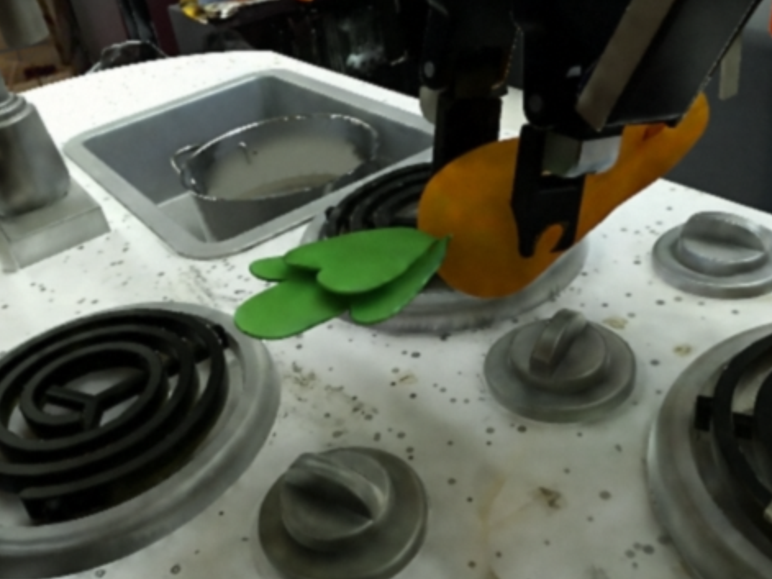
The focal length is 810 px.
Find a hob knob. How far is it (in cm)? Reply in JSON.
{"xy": [561, 346], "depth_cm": 27.8}
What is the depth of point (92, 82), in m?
0.710
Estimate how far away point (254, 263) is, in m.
0.220
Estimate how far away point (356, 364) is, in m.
0.313
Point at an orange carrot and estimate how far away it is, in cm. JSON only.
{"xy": [481, 261], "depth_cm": 22.4}
